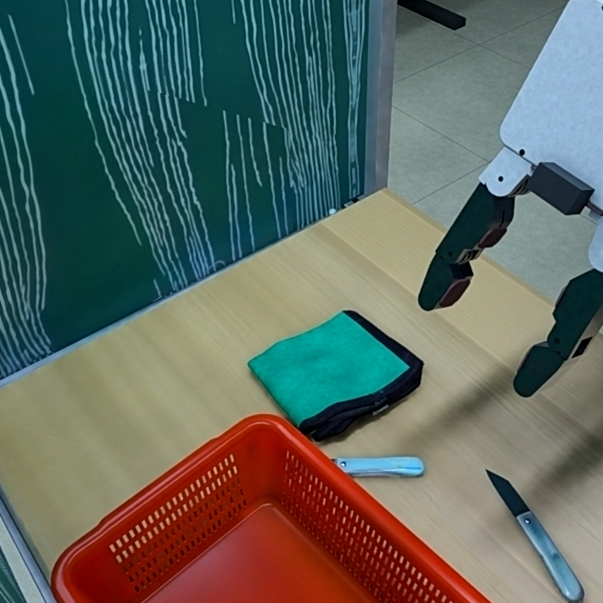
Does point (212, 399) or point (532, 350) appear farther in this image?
point (212, 399)

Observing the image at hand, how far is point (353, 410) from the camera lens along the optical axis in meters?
0.868

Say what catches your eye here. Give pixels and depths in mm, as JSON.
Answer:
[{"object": "light blue handled knife", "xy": [399, 468], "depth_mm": 841}, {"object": "grey handled knife", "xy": [553, 564], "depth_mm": 757}, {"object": "green cloth", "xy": [327, 399], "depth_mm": 873}, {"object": "red plastic basket", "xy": [270, 561], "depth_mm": 778}]

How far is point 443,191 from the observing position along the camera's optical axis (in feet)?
8.018

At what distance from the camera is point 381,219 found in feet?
3.839

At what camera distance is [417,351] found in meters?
0.977

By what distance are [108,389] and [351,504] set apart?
0.381 metres

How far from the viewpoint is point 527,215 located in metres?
2.340

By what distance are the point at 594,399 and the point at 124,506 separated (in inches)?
22.11

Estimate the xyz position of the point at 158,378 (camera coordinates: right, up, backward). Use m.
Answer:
(-0.181, -0.098, -0.961)

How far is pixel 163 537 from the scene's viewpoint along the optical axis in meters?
0.746

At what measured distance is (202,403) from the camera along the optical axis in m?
0.931

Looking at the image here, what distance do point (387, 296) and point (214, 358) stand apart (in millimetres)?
254

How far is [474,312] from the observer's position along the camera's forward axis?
102.2cm

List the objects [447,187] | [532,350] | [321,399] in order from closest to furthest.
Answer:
[532,350] < [321,399] < [447,187]

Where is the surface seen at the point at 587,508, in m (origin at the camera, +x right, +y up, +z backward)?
(0.307, -0.222, -0.811)

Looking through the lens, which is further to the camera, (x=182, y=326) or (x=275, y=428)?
(x=182, y=326)

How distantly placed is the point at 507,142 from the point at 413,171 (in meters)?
1.948
